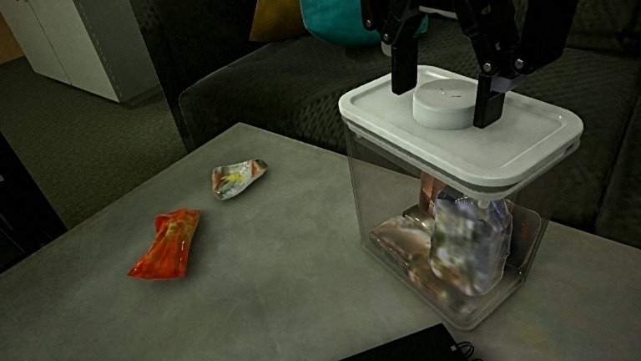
Query: At what distance from the camera does the snack wrapper at (236, 182) appear, in mm? Reply in plain English.
Result: The snack wrapper at (236, 182) has a depth from the camera of 507 millimeters.
Query: At what distance from the camera does the orange snack bag appear, in mm? Reply in plain English.
Result: The orange snack bag has a depth from the camera of 412 millimeters.
Query: Measure longest side of the snack wrapper at (236, 182). In mm, please. Reply in plain English.
Result: The longest visible dimension of the snack wrapper at (236, 182) is 62 millimeters.
Query: Tell me how far it is between the snack wrapper at (236, 182) and the orange snack bag at (161, 255). In mm, please. Reply in plain English.
Result: Taking depth into account, the snack wrapper at (236, 182) and the orange snack bag at (161, 255) are 132 millimeters apart.
